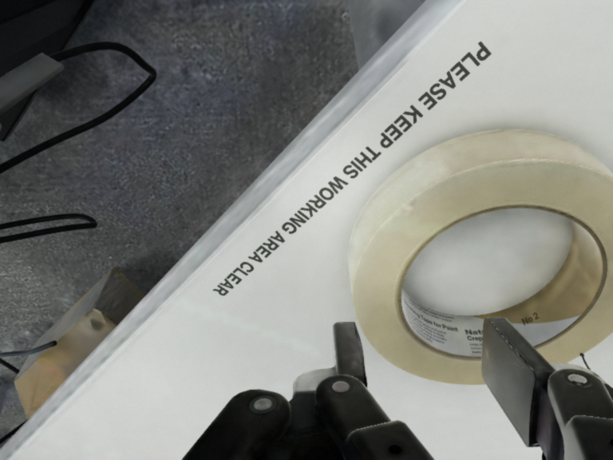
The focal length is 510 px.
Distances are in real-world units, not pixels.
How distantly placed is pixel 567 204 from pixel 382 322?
0.08 m

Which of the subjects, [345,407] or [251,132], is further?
[251,132]

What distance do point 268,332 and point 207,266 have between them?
4.9 cm

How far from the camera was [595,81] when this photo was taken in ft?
0.59

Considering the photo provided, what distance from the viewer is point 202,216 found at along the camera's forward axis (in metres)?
1.09

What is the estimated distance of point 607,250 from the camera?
0.619 feet

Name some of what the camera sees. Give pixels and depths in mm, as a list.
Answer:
- beige masking tape [437,172]: 178 mm

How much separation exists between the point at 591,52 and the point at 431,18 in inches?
2.19

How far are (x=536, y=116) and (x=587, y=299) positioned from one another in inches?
3.11

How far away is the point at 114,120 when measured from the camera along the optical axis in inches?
38.03

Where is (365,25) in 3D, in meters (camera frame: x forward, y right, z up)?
(0.344, 0.040, 0.139)

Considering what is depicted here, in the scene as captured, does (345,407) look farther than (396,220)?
No

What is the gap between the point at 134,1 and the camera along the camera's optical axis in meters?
0.85

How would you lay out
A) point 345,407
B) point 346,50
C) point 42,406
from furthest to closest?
point 346,50, point 42,406, point 345,407

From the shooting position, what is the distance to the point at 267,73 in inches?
36.00

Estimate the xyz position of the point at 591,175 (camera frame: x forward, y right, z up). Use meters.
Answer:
(0.171, 0.096, 0.019)

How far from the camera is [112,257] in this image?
1155 millimetres

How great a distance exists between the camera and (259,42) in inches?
34.78
